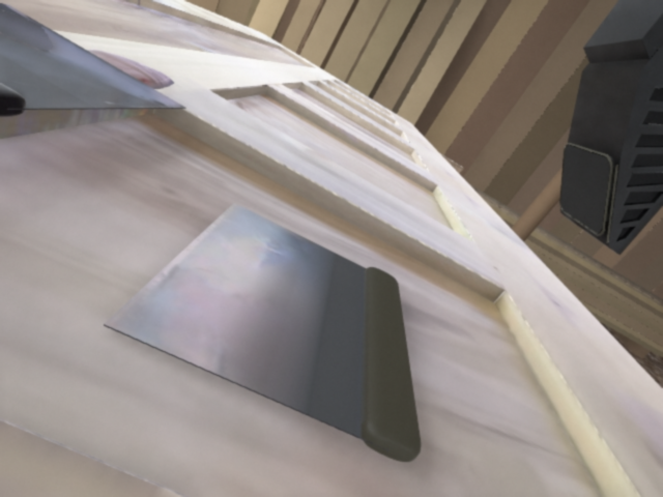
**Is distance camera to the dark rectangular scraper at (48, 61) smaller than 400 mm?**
Yes.

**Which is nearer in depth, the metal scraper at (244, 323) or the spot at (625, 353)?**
The metal scraper at (244, 323).

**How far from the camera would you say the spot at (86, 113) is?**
188 mm.

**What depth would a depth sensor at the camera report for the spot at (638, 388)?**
246 mm.

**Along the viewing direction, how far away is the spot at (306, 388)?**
115 mm.

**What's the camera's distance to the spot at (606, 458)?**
159 mm.

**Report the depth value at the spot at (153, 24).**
542 mm.

